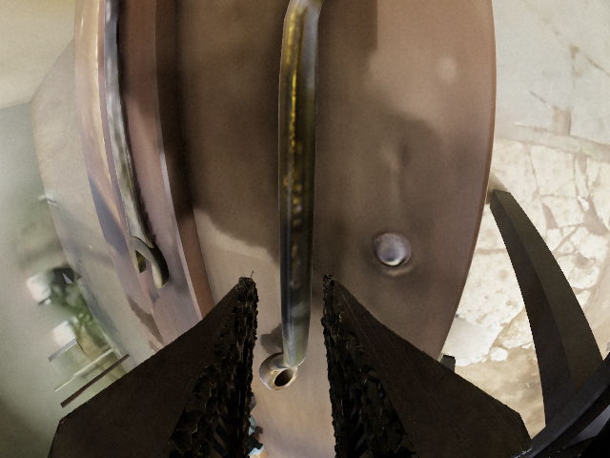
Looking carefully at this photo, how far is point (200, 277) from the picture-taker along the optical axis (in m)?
0.162

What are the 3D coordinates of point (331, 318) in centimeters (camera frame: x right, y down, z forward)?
(0.8, 2.7, 8.1)

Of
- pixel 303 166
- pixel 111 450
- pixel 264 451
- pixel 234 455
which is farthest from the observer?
pixel 264 451

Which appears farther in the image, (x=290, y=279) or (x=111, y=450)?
(x=290, y=279)

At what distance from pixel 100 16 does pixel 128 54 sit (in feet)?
0.184

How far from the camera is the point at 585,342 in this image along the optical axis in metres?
0.131

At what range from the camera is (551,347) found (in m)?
0.155

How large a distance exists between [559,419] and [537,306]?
0.148 metres

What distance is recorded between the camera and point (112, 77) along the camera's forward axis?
11.0 cm

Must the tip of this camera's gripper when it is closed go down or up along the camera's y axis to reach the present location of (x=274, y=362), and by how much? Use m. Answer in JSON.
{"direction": "down", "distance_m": 0.052}

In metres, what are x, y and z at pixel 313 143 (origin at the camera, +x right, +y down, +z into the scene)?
(0.003, -0.030, 0.094)

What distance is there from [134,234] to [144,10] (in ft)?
0.426

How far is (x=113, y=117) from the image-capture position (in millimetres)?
121

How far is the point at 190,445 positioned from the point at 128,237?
182mm

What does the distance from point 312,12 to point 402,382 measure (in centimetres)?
10.4

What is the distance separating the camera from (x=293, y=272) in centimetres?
10.7

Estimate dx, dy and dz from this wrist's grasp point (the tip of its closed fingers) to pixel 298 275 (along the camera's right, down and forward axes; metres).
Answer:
(0.003, -0.004, 0.011)

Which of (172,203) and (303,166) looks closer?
(303,166)

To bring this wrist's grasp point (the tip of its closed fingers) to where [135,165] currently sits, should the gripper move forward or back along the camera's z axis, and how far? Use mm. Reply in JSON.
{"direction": "forward", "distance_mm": 37}

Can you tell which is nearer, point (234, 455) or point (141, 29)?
point (234, 455)

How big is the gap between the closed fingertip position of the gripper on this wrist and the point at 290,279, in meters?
0.010

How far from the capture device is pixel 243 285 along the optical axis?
81 mm

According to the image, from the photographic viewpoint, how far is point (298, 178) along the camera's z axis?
0.095 metres

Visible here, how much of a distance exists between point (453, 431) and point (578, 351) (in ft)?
0.737

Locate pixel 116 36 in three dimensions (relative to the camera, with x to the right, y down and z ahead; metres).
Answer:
(-0.101, -0.103, 0.101)

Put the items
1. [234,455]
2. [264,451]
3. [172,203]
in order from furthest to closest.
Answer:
[264,451]
[172,203]
[234,455]

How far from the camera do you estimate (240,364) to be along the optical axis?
0.257 ft
